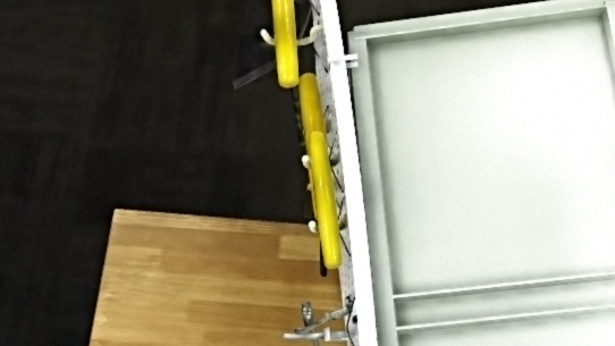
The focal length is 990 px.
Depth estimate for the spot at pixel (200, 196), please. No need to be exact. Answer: Looks like 6 feet.
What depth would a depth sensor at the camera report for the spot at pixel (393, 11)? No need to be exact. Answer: Looks like 7 feet.
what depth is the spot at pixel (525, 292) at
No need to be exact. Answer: I'd say 2 feet.
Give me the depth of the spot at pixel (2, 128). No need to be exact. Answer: Close to 7 feet.
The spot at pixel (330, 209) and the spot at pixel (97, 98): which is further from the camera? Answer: The spot at pixel (97, 98) is further.
